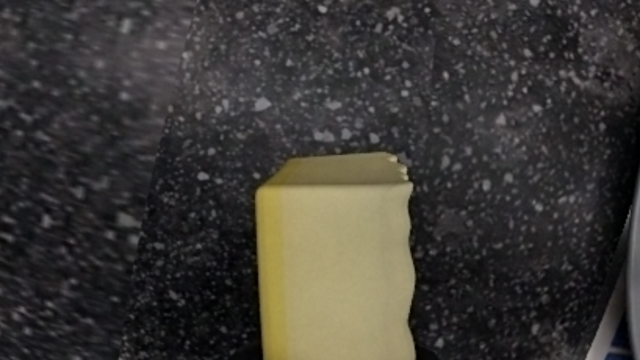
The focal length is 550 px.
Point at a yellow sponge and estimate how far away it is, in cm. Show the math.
Pixel: (312, 237)
Edges: (261, 321), (408, 318)
Apparent size = √((408 − 261)² + (321 − 318)²) = 147 px
True size ≈ 2.8 cm
Depth = focal length × true size / apparent size = 550 × 2.8 / 147 = 10.5 cm
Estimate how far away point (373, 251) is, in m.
0.098
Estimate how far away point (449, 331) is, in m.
0.214
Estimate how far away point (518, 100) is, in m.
0.203
